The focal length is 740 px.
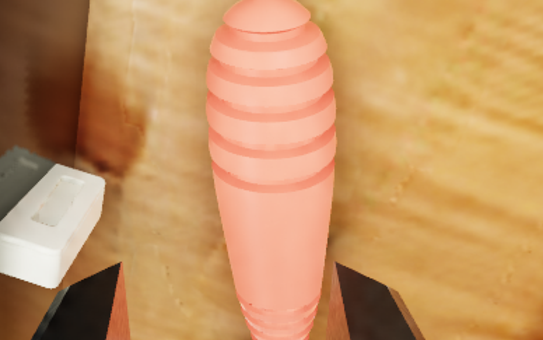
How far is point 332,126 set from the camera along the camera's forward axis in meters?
0.140

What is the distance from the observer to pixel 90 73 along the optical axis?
0.154m

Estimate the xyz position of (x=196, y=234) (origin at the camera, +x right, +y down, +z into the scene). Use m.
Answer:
(-0.017, 0.015, 0.173)

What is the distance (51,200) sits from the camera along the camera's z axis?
14.8cm

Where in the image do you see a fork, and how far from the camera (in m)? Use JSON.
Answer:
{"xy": [266, 182], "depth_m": 0.138}

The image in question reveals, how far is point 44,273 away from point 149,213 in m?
0.038

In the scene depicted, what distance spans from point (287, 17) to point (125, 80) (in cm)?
4.5

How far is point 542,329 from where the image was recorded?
6.69 inches

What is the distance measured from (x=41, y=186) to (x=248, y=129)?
0.048 m

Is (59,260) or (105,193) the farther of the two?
(105,193)

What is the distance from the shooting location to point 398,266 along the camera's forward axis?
0.550ft

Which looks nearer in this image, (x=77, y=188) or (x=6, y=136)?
(x=6, y=136)

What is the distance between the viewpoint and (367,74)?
0.144m

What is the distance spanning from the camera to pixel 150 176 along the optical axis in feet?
0.546

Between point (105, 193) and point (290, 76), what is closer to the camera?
point (290, 76)

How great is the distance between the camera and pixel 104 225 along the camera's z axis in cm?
17.7

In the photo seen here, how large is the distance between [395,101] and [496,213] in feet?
0.107

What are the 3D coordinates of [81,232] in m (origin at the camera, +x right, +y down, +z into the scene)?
(-0.038, 0.013, 0.148)
